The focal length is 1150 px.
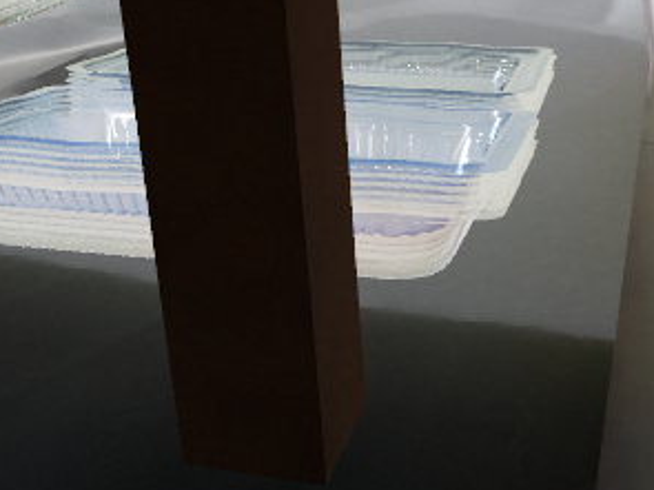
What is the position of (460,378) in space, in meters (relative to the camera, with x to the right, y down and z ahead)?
(0.036, 0.035, 0.309)

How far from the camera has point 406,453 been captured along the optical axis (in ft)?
0.92

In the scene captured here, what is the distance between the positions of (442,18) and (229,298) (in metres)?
0.44

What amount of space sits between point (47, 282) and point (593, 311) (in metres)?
0.17

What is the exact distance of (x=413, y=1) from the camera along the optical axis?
70.0 cm

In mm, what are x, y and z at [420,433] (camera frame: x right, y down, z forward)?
(23, 46, 287)

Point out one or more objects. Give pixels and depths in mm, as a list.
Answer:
- stacked empty boxes (382, 94): 420 mm
- empty clear plastic containers (56, 220): 347 mm

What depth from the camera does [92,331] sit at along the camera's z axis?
13.33 inches

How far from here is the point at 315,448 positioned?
266 millimetres

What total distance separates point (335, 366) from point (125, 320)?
9.6cm

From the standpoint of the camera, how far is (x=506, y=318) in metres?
0.34

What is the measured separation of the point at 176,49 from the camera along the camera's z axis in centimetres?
23.3

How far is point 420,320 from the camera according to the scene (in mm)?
338

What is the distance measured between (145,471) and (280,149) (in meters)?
0.09

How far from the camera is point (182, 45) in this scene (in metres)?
0.23
